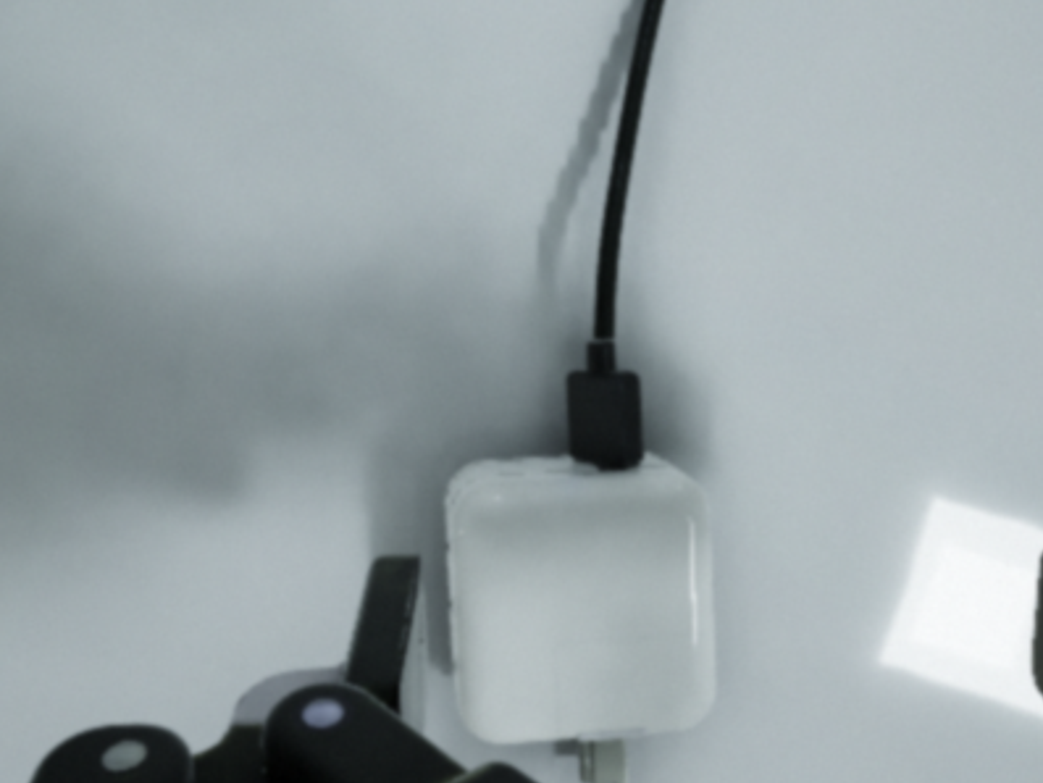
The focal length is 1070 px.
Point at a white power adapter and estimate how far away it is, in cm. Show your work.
Location: (600, 660)
Opposite edges: (452, 642), (714, 630)
Span in the image = sqrt((714 - 452)^2 + (642 - 630)^2) = 262 px
Physical span: about 4.5 cm
Distance = focal length * physical span / span in the image = 1070 * 4.5 / 262 = 18.4 cm
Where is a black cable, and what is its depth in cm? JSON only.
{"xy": [608, 274], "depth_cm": 19.1}
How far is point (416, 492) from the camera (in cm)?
20.5
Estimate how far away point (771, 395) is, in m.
0.21
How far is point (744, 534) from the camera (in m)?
0.21
